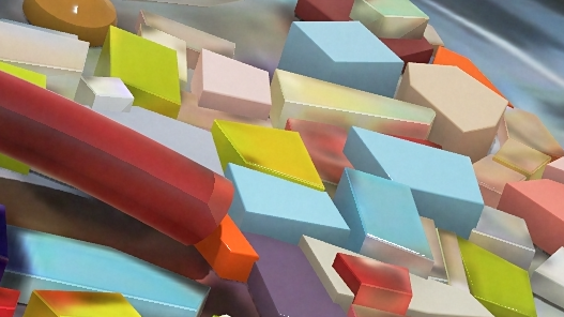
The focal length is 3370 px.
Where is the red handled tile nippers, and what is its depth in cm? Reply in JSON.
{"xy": [149, 184], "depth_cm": 49.0}
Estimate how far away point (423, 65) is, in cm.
56.5
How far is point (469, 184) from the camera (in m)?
0.53
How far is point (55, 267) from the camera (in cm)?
47.9
